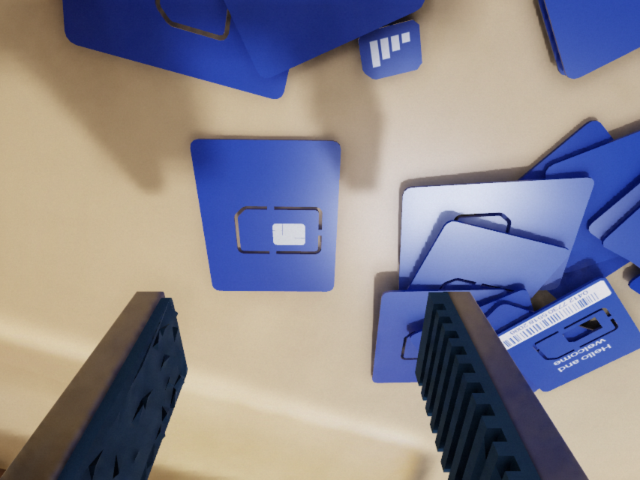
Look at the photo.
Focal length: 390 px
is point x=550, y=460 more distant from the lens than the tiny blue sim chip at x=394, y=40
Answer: No.
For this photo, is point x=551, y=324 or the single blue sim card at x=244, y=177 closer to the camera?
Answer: The nearer one is the single blue sim card at x=244, y=177.
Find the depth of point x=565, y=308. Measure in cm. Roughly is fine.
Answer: 14 cm from the camera.
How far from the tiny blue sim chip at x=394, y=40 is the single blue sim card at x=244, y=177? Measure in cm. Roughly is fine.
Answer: 6 cm
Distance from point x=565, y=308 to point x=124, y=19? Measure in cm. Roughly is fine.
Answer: Approximately 16 cm.
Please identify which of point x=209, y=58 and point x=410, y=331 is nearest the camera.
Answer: Point x=209, y=58 sits closer.
